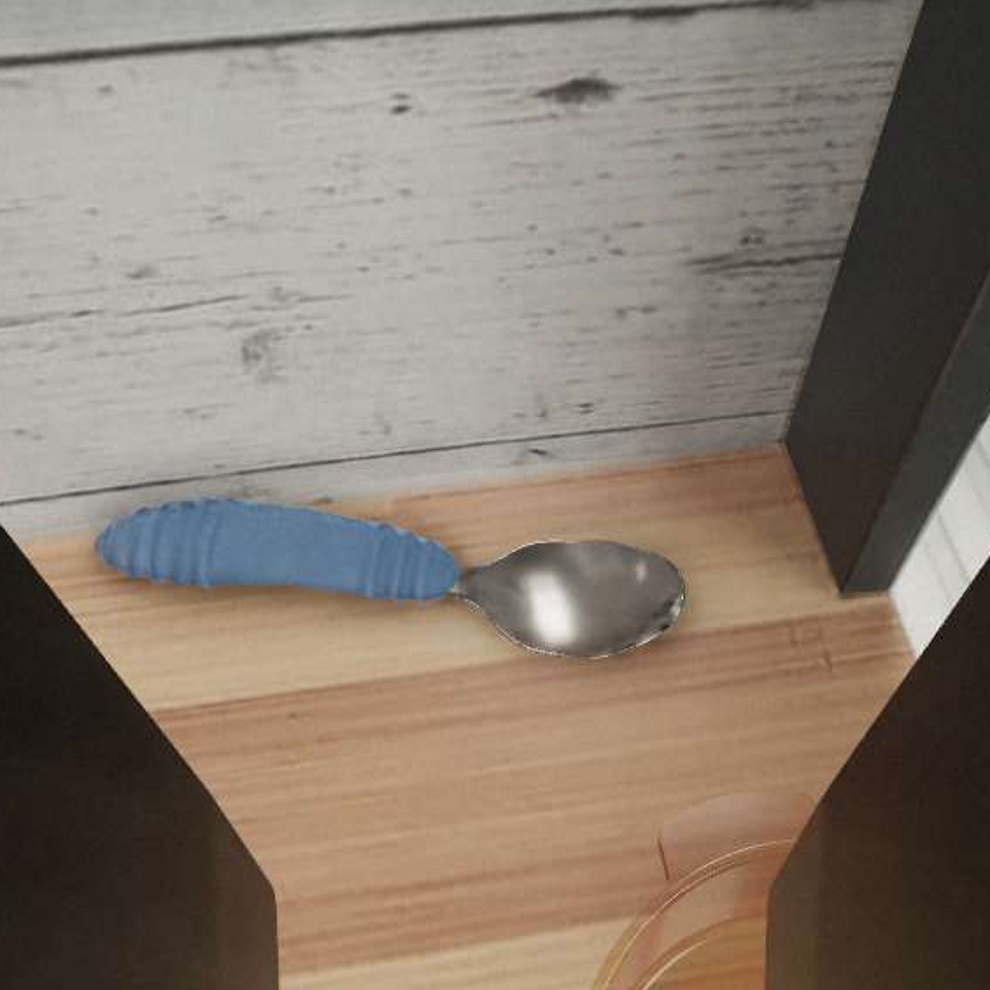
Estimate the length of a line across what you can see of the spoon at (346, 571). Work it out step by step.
True size: about 13.5 cm
Endpoints: (94, 542), (681, 610)
Apparent size = sqrt((681 - 94)^2 + (610 - 542)^2) = 591 px
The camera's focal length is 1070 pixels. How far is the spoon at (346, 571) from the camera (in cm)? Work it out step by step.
Distance from the camera = focal length * true size / apparent size = 1070 * 13.5 / 591 = 24.4 cm
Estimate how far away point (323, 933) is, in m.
0.211
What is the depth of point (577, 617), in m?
0.247
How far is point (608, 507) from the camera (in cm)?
26.6
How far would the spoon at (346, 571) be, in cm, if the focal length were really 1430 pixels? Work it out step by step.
Distance from the camera = focal length * true size / apparent size = 1430 * 13.5 / 591 = 32.7 cm
